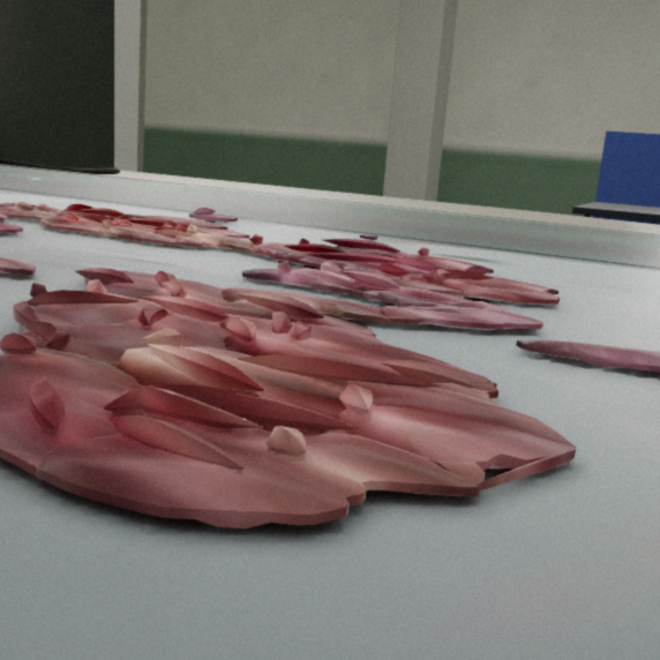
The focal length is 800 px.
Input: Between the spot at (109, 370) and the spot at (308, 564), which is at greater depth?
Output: The spot at (109, 370).
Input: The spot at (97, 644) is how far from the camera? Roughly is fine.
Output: 0.06 meters.
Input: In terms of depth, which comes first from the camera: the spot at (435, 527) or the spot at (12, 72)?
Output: The spot at (435, 527).
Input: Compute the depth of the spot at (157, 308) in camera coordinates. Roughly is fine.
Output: 0.16 meters.
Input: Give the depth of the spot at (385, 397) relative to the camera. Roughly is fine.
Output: 0.12 meters.
